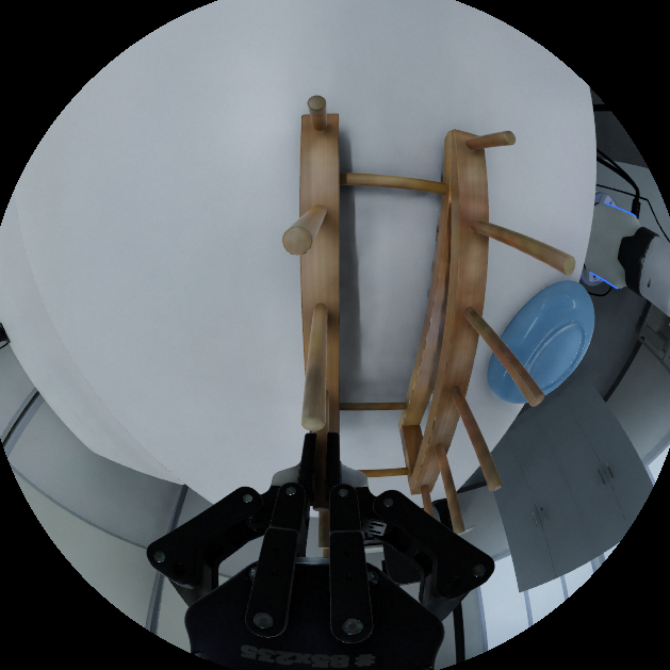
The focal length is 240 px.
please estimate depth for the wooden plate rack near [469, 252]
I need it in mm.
131 mm.

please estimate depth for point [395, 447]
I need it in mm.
354 mm.

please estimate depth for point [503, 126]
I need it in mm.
111 mm.

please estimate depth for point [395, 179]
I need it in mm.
133 mm.

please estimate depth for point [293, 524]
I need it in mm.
71 mm.

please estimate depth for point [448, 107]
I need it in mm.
110 mm.

